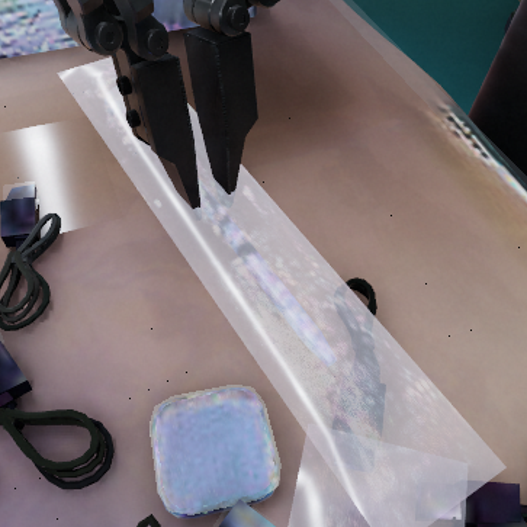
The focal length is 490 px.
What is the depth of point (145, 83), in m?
0.140
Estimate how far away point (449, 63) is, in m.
1.733
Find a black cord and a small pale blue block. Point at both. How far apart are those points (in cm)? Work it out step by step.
Black cord: pixel (482, 523), depth ≈ 15.3 cm
Small pale blue block: pixel (201, 453), depth ≈ 16.1 cm
Difference in the image plane ≈ 9.0 cm
Depth difference = 16.1 - 15.3 = 0.8 cm
Total distance = √(difference in the image plane² + depth difference²) = √(9.0² + 0.8²) = 9.0 cm
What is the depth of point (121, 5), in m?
0.126
